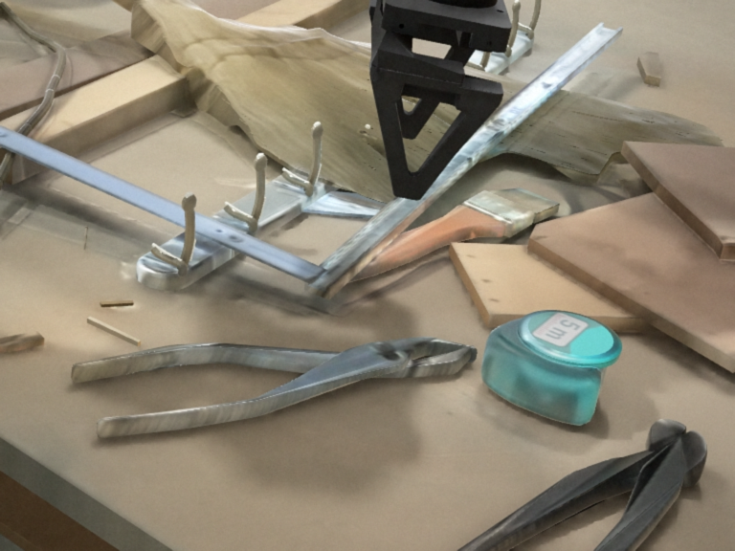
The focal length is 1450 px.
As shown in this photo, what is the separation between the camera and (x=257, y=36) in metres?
1.058

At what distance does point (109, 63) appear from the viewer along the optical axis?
1.073 meters

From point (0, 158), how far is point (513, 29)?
0.501 meters

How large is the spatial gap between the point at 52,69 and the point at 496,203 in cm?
34.3

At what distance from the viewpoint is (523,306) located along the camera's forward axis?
2.725 feet

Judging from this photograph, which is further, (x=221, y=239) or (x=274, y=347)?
(x=221, y=239)

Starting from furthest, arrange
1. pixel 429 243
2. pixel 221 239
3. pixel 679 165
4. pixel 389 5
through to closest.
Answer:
1. pixel 679 165
2. pixel 429 243
3. pixel 221 239
4. pixel 389 5

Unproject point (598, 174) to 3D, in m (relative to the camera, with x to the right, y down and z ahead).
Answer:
(0.165, -0.072, 1.033)

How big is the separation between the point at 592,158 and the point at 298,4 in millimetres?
326

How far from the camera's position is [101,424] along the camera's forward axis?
0.665 meters

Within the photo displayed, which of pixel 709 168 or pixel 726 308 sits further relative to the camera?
pixel 709 168

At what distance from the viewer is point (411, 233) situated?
89.0 cm

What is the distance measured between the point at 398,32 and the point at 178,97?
353mm

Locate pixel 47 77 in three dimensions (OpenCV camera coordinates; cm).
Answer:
(-22.8, -14.1, 103.0)

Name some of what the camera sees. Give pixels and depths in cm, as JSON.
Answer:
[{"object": "brown board", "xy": [651, 246], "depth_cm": 91.0}, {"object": "silver metal hook rail", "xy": [256, 213], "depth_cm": 86.2}, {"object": "teal tape measure", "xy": [525, 352], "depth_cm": 73.3}, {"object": "silver pliers", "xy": [316, 380], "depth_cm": 72.3}]

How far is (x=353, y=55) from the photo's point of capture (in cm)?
107.7

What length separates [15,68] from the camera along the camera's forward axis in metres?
1.038

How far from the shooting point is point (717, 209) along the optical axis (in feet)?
3.132
